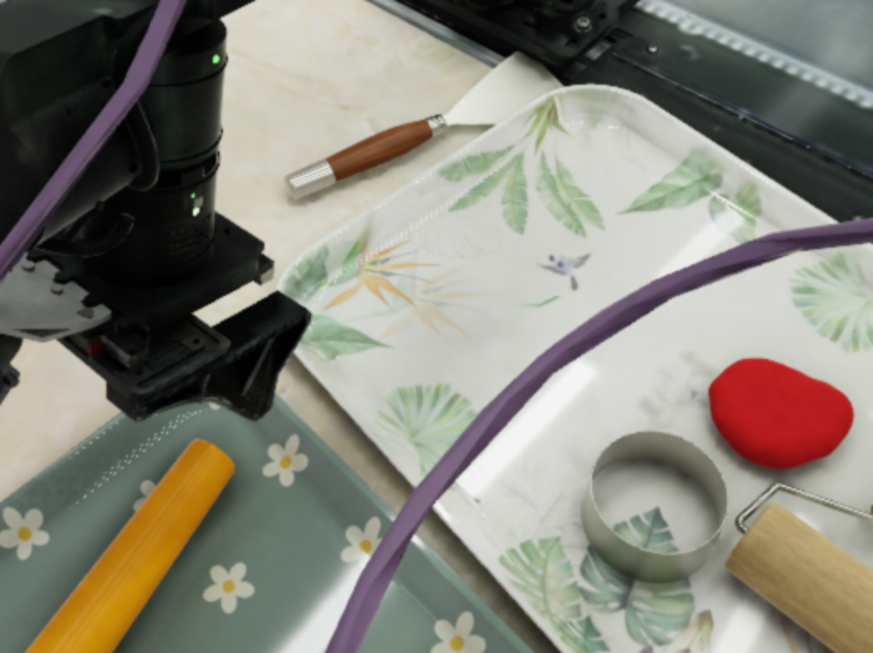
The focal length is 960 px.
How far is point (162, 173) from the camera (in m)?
0.383
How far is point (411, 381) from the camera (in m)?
0.573
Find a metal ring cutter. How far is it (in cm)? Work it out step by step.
Location: (646, 567)
Edge pixels: (630, 577), (678, 435)
Span in the image = √((678 - 630)² + (577 - 435)²) = 150 px
Physical span ≈ 7.6 cm
Distance from the camera = focal length × physical span / span in the image = 960 × 7.6 / 150 = 48.6 cm
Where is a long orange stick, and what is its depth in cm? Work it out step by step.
Location: (110, 613)
Edge pixels: (106, 550), (154, 588)
Span in the image = √((154 - 106)² + (588 - 550)²) = 61 px
Physical span ≈ 3.2 cm
Distance from the camera = focal length × physical span / span in the image = 960 × 3.2 / 61 = 50.4 cm
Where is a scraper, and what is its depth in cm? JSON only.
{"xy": [484, 108], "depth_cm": 70.3}
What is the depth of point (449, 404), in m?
0.561
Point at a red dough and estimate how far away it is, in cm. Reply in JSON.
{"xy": [790, 434], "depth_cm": 50.3}
